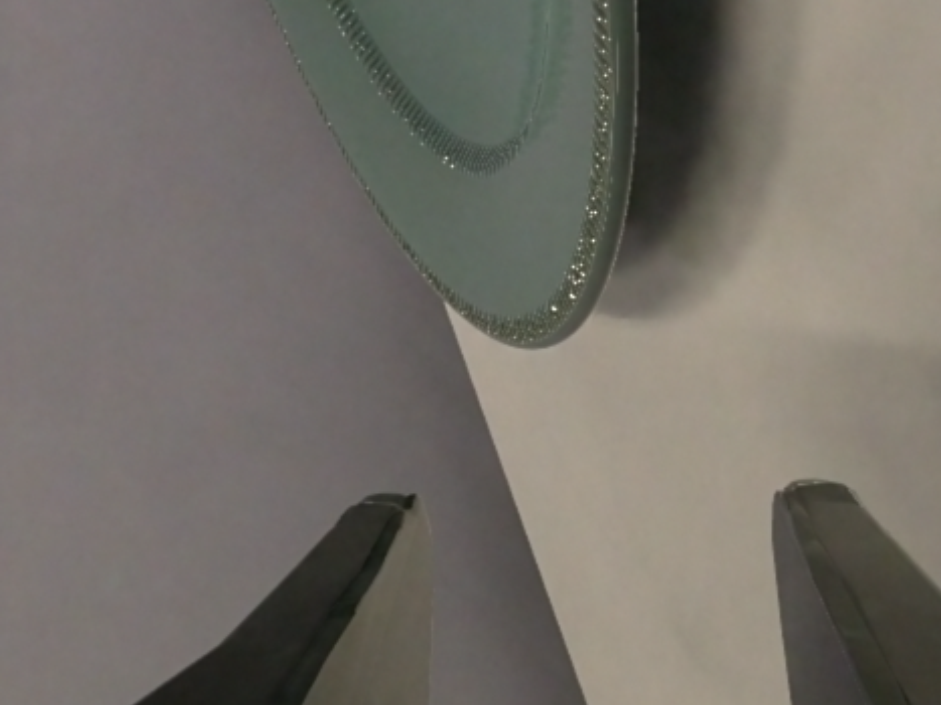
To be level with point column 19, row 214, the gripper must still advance 0.183 meters.
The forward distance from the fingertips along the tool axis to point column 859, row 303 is 0.035 meters.
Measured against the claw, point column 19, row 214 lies left.
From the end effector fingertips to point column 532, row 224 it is 0.084 meters.
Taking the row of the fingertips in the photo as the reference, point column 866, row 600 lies below it.
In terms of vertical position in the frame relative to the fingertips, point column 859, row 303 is further up.
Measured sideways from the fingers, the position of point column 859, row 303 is 0.031 meters right.
